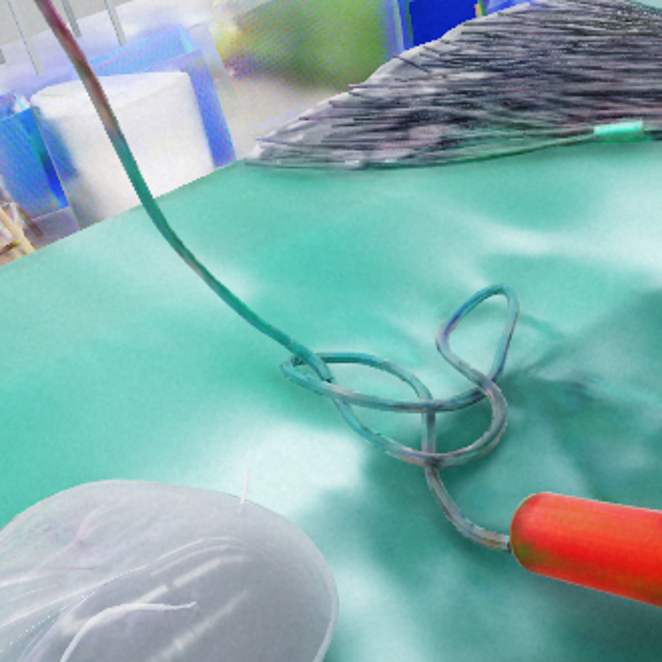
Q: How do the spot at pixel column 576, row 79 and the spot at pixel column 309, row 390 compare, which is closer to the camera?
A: spot at pixel column 309, row 390
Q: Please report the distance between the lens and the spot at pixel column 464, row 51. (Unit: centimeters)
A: 106.7
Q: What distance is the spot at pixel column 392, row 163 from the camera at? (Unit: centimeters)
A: 95.0
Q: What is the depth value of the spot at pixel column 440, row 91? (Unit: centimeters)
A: 100.1
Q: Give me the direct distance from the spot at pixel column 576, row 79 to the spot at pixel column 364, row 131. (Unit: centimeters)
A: 21.8
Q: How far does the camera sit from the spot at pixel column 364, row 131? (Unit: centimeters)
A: 99.6
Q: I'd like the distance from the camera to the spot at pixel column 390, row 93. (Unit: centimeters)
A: 104.4
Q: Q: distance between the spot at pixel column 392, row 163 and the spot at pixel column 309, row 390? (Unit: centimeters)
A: 39.6
